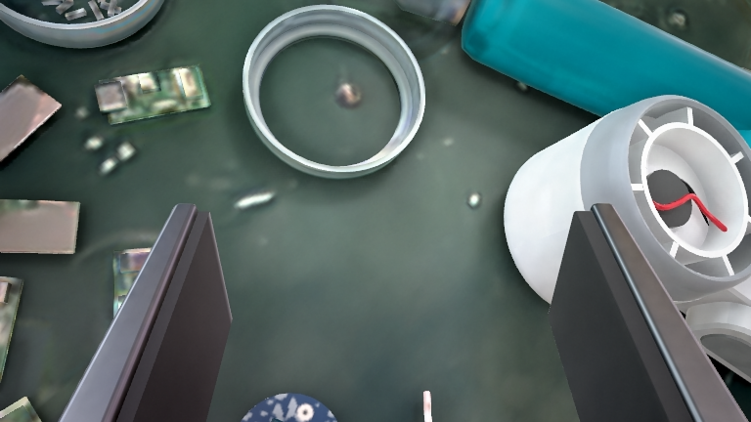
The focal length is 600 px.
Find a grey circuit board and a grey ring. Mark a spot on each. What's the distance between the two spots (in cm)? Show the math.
Grey circuit board: pixel (22, 218), depth ≈ 16.6 cm
Grey ring: pixel (409, 68), depth ≈ 20.4 cm
Difference in the image plane ≈ 12.1 cm
Depth difference = 20.4 − 16.6 = 3.8 cm
Total distance = √(difference in the image plane² + depth difference²) = √(12.1² + 3.8²) = 12.7 cm
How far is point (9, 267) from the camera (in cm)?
16.6
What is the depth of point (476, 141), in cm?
21.2
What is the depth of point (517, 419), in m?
0.19
